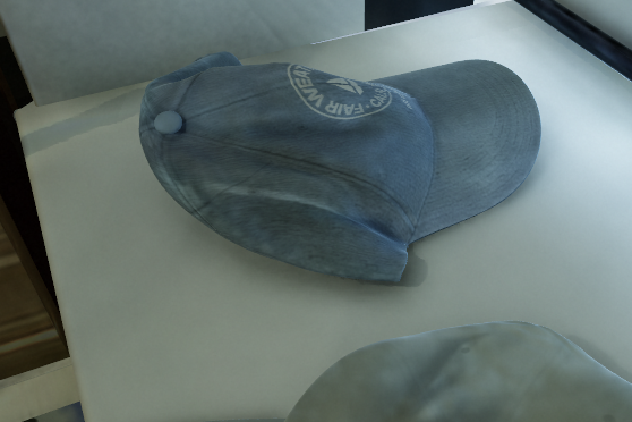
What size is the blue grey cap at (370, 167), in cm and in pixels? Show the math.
Physical size ≈ 22.6 cm
Edges: (147, 161), (530, 173)
Apparent size = sqrt((530 - 147)^2 + (173 - 161)^2) = 383 px
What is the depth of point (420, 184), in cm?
37.4
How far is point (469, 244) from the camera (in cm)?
37.6
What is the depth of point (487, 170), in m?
0.395
